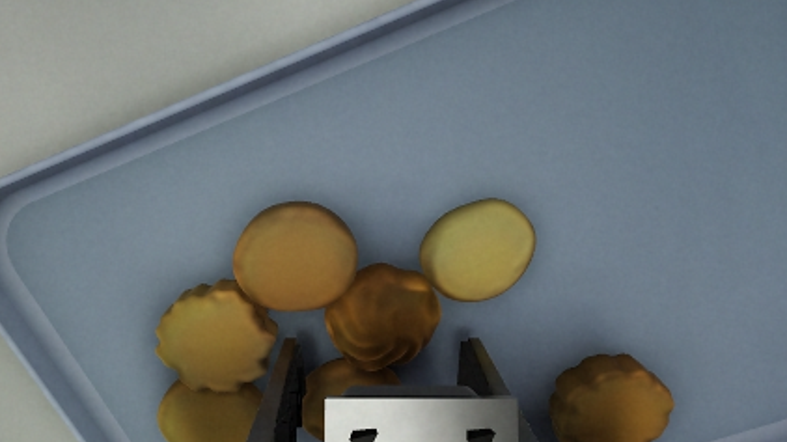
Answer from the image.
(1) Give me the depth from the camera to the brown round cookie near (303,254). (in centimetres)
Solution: 17.3 centimetres
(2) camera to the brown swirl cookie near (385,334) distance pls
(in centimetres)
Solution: 18.1 centimetres
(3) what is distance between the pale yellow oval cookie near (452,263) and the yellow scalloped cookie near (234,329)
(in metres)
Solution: 0.083 metres
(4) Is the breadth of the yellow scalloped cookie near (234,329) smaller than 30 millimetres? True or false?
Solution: false
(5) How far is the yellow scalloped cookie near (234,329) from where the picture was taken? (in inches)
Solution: 7.1 inches
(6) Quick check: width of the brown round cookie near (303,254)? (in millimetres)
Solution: 44 millimetres
